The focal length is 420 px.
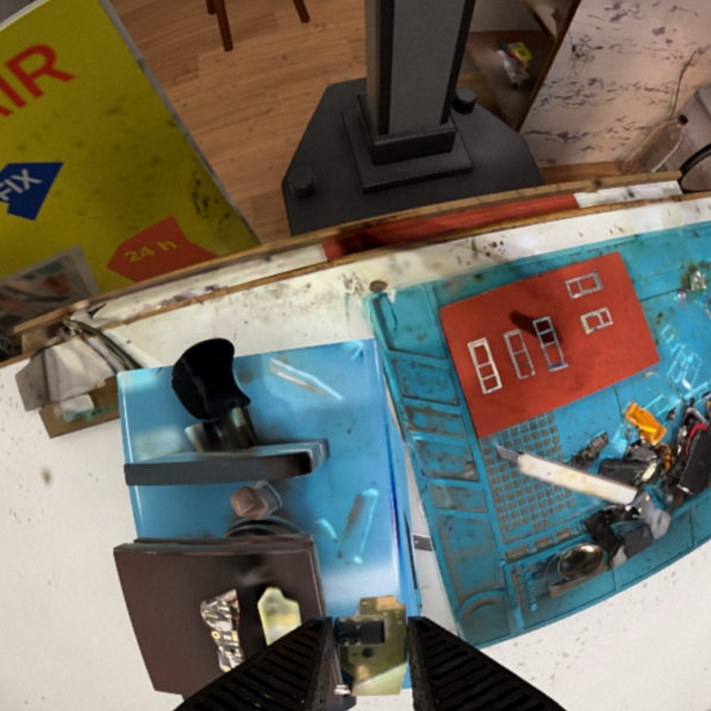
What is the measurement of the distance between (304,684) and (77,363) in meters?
0.347

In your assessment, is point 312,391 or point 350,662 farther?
point 312,391

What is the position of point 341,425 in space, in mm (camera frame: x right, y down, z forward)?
(-7, 36, 214)

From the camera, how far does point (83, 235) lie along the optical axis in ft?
2.286

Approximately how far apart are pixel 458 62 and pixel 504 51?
623mm

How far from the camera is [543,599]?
278 mm

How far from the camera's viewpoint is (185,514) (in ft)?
0.695

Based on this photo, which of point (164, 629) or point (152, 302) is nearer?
point (164, 629)

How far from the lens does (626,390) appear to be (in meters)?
0.296

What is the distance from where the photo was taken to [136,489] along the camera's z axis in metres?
0.215

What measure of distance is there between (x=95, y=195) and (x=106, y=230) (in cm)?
12.5

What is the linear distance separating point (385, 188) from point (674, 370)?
68.1 cm

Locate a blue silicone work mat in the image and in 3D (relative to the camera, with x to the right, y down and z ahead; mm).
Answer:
(509, 546), at (116, 148, 285)

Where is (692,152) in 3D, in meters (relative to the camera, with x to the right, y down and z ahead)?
(1.014, -0.595, 0.870)

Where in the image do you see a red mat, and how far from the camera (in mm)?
(633,349), 294 mm

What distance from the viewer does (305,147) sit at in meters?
0.860

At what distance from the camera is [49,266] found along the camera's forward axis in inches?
29.95

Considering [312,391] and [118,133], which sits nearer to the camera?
[312,391]

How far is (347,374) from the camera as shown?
218 mm
